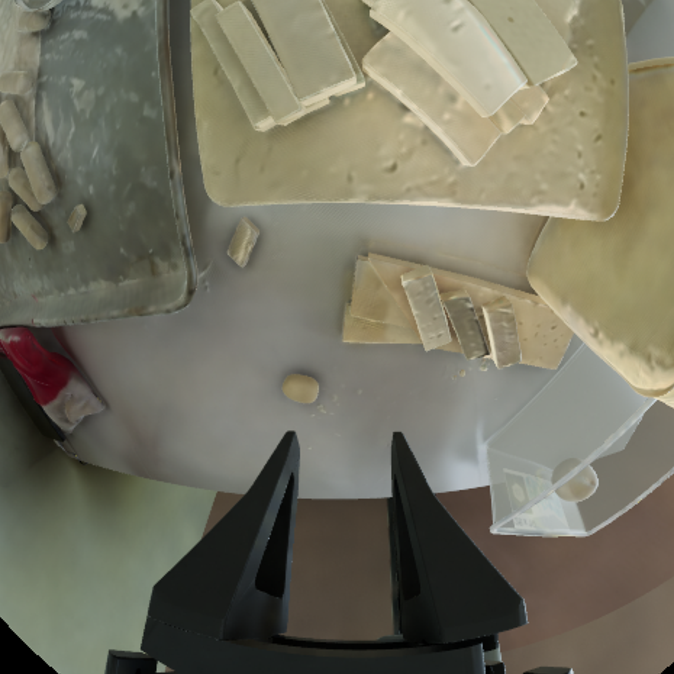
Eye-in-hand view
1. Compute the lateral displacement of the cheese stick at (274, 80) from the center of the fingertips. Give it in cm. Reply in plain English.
The horizontal offset in the image from the tool tip to the cheese stick at (274, 80) is 1.9 cm left.
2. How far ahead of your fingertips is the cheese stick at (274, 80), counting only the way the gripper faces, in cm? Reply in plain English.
Depth-wise, along the approach, the cheese stick at (274, 80) lies in front of the fingers by 3.3 cm.
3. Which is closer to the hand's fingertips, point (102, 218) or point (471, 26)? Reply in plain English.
Of point (102, 218) and point (471, 26), the one the claw is nearest to is point (471, 26).
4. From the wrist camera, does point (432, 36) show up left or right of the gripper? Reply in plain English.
Relative to the gripper, point (432, 36) is on the right.
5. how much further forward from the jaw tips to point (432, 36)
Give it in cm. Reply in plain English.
Only counting the approach direction, point (432, 36) is forward of the fingertip plane by 3.0 cm.
